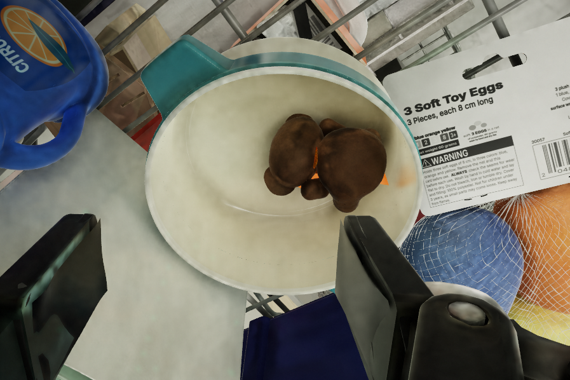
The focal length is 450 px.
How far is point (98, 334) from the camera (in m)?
0.169
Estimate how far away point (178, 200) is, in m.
0.244
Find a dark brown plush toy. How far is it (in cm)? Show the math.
Location: (350, 171)
Edge pixels: (270, 149), (386, 177)
Size in the image = √((386 − 270)² + (177 − 149)²) = 119 px
Physical size ≈ 6.0 cm
Distance = focal length × physical size / size in the image = 450 × 6.0 / 119 = 22.7 cm
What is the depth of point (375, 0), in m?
0.210
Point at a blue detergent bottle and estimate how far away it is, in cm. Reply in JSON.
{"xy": [4, 38], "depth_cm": 17.2}
